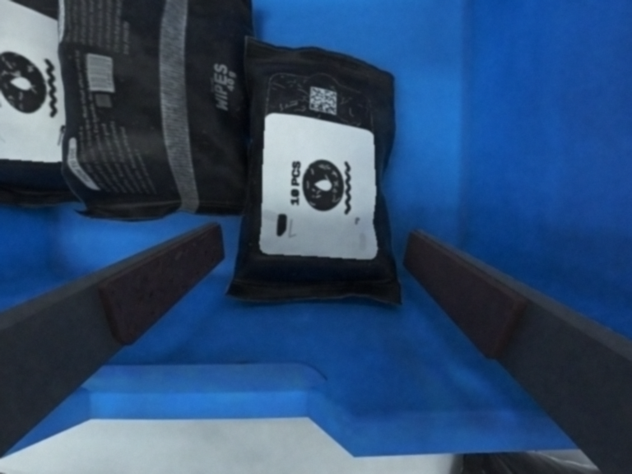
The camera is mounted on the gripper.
How much distance separates the camera from the black packet seen at [320, 178]?
(A) 1.7 in
(B) 0.9 in
(C) 3.4 in
(D) 0.4 in
C
Compute the depth of the point at [625, 300] in camera coordinates.
(A) 2.6 in
(B) 4.7 in
A
Where along the depth axis is the point at [125, 237], counting from the camera?
(A) 1.7 in
(B) 4.8 in
(C) 2.9 in
(D) 8.1 in
B
